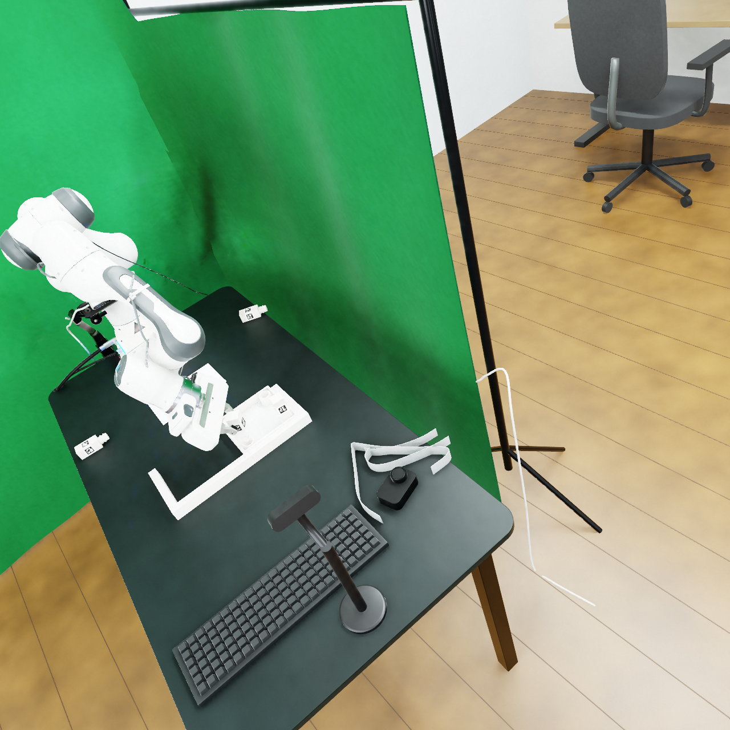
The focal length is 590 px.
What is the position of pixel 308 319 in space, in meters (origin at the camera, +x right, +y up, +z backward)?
(-0.229, 0.183, -2.386)

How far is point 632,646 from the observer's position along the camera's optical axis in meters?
1.59

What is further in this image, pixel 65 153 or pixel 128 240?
pixel 65 153

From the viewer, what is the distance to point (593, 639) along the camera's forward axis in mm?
1634

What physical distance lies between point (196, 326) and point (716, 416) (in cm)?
177.2

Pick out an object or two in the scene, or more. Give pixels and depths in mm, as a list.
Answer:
- strap [417,451]: 1297 mm
- black box [393,497]: 1227 mm
- keyboard [297,588]: 1140 mm

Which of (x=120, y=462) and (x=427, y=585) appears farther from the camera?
(x=120, y=462)

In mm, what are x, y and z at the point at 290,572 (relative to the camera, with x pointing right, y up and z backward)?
(-149, -413, -1176)

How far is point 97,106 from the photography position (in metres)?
1.97

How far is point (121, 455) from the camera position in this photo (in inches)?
62.77

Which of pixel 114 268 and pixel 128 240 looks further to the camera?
pixel 128 240

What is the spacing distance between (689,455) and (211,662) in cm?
163.5

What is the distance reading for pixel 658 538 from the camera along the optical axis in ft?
5.86

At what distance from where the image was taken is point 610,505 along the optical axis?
190.7cm

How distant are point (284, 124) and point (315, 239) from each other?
0.40 metres

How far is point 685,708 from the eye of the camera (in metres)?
1.47

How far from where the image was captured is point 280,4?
130.1cm

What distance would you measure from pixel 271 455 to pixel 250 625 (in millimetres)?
425
